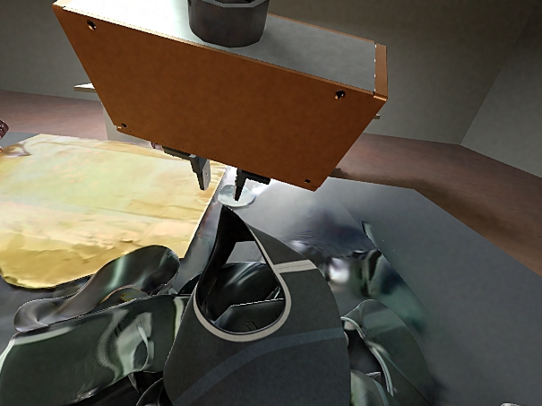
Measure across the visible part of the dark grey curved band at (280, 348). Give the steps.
Physical span ≈ 15.1 cm
Opposite edges: (183, 314), (351, 374)
Apparent span = sqrt((351 - 183)^2 + (374 - 314)^2) = 178 px
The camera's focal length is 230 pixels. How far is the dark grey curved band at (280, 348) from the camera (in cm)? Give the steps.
Distance from the camera = focal length * physical span / apparent span = 230 * 15.1 / 178 = 19.5 cm
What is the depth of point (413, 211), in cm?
73.4
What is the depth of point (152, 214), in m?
0.573
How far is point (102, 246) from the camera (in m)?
0.462
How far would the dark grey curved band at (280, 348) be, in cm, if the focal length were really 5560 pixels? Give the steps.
Distance from the camera = focal length * physical span / apparent span = 5560 * 15.1 / 178 = 471.7 cm
